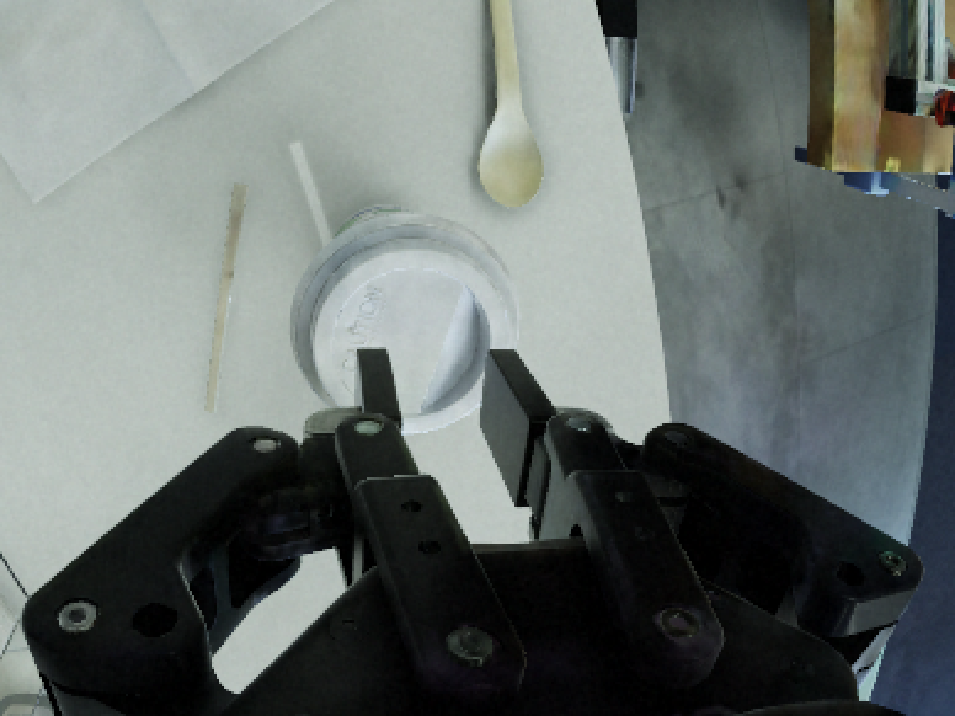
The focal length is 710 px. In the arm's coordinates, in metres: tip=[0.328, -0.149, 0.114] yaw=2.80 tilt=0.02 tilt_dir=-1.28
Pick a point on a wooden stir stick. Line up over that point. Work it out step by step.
Wooden stir stick: pixel (222, 316)
Going straight down, the gripper lands at: (398, 279)
Offset right in the image ≈ -0.083 m
Offset up in the image ≈ -0.060 m
Image right, in the arm's axes = (cos(yaw), sin(yaw)) = (cos(2.80), sin(2.80)) = (-0.942, 0.335)
Image up, in the arm's axes = (-sin(yaw), cos(yaw)) = (-0.335, -0.942)
Move = offset right * image right + offset up * image up = -0.083 * (-0.942, 0.335) + (-0.060) * (-0.335, -0.942) = (0.098, 0.029) m
Goal = tip + move = (0.328, -0.149) + (0.098, 0.029) = (0.426, -0.120) m
Length of the move = sqrt(0.098^2 + 0.029^2) = 0.102 m
Lined up to begin with (within 0.02 m)? 0.102 >= 0.02, so no
